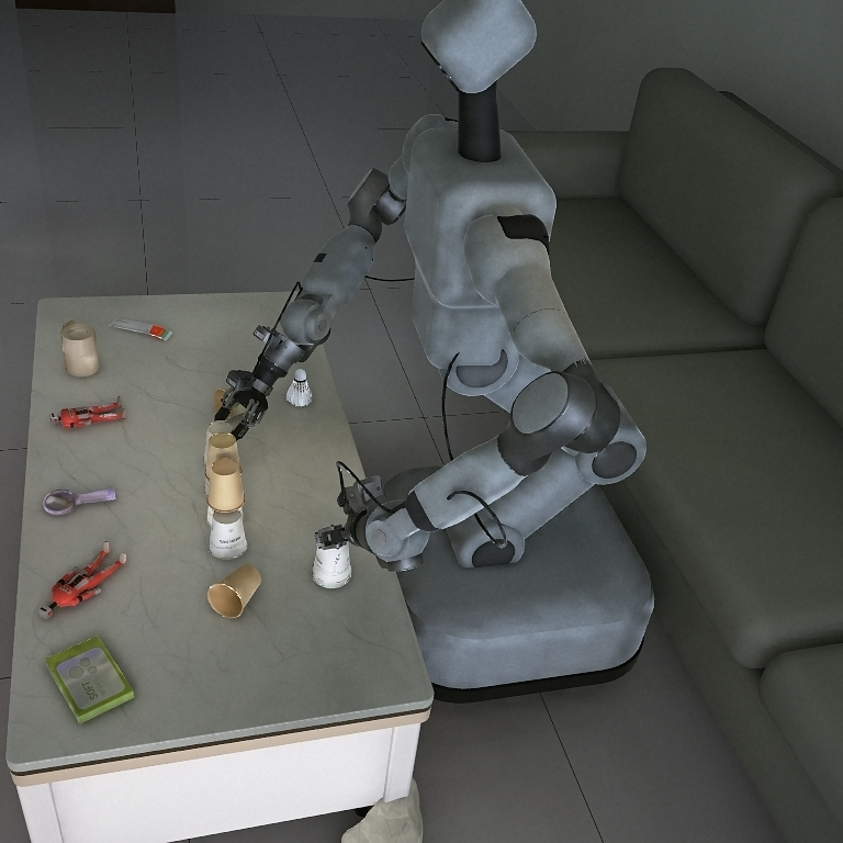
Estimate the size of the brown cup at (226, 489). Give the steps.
Real size ~ 10.3 cm
Opposite edges: (226, 457), (226, 512)
Apparent size = 512 - 457 = 55 px
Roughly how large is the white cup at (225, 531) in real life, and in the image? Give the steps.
Real size ~ 9.3 cm
Opposite edges: (225, 512), (227, 559)
Apparent size = sqrt((227 - 225)**2 + (559 - 512)**2) = 47 px
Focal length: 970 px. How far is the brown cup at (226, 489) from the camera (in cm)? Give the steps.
Distance = focal length * real size / apparent size = 970 * 10.3 / 55 = 181.7 cm
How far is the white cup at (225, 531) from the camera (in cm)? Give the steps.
Distance = focal length * real size / apparent size = 970 * 9.3 / 47 = 191.9 cm
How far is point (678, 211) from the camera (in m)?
3.023
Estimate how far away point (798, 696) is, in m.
1.767
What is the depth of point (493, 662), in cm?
204.0
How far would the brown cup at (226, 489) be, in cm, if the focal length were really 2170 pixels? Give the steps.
Distance = focal length * real size / apparent size = 2170 * 10.3 / 55 = 406.4 cm
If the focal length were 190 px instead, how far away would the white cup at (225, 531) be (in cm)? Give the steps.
Distance = focal length * real size / apparent size = 190 * 9.3 / 47 = 37.6 cm
